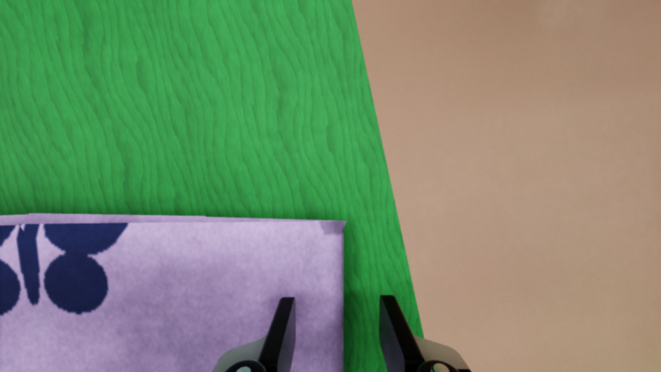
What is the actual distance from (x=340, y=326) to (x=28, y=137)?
0.562 feet

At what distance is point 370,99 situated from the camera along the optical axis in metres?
0.123

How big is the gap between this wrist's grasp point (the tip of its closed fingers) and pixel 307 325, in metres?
0.017

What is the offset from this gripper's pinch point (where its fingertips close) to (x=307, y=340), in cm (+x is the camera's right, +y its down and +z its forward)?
(-1.4, 1.5, 0.7)

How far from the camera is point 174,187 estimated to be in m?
0.125

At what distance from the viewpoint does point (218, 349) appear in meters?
0.119

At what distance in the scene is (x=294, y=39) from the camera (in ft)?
0.391

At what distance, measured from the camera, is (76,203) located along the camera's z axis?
125mm

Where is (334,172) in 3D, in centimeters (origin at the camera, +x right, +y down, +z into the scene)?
(0.2, -0.6, 12.6)

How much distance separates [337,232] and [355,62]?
0.080 m

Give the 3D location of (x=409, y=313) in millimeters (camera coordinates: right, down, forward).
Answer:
(41, 66, 134)

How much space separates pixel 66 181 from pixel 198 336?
0.098 m

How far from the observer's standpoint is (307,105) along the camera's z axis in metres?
0.122

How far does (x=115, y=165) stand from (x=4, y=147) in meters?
0.051

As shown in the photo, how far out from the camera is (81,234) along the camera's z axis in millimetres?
114

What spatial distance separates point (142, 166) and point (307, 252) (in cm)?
9.0

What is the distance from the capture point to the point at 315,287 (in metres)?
0.118

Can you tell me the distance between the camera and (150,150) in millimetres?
123

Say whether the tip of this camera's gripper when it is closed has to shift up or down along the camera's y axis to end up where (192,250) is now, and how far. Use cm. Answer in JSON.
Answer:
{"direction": "up", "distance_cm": 2.8}

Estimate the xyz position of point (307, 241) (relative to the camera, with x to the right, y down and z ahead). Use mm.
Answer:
(-10, 25, 116)

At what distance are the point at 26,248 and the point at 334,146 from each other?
145 millimetres
